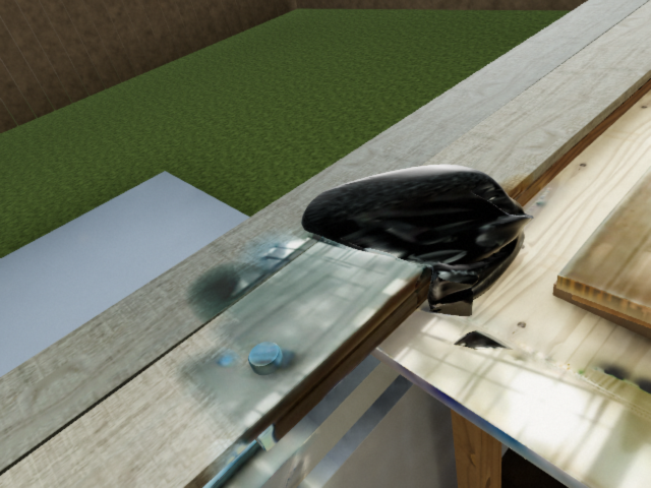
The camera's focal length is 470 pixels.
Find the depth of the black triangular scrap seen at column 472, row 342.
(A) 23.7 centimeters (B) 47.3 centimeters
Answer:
(B) 47.3 centimeters
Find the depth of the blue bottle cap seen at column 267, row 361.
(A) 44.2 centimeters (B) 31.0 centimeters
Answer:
(A) 44.2 centimeters
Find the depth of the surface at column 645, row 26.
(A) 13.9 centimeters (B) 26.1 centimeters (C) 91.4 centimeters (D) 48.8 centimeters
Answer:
(C) 91.4 centimeters
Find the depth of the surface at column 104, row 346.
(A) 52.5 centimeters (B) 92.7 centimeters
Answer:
(A) 52.5 centimeters
